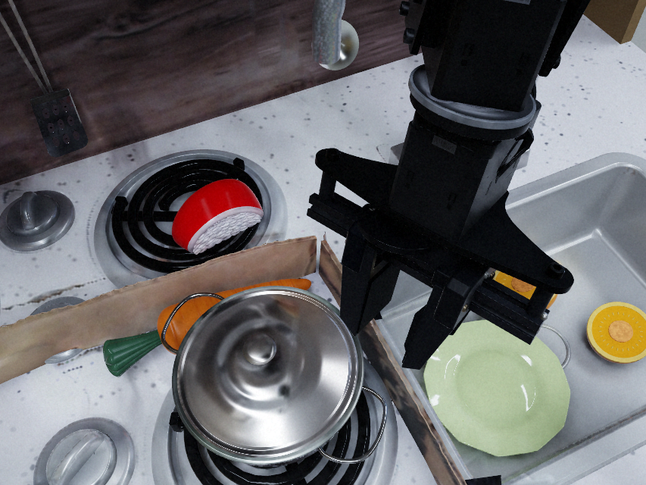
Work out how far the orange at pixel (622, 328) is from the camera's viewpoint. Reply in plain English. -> The orange at pixel (622, 328) sits 40.6 centimetres from the camera.
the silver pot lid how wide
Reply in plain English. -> From the image, the width of the silver pot lid is estimated at 8.7 centimetres.
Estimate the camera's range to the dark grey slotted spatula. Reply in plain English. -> From where the picture was taken, the dark grey slotted spatula is about 38.5 centimetres away.
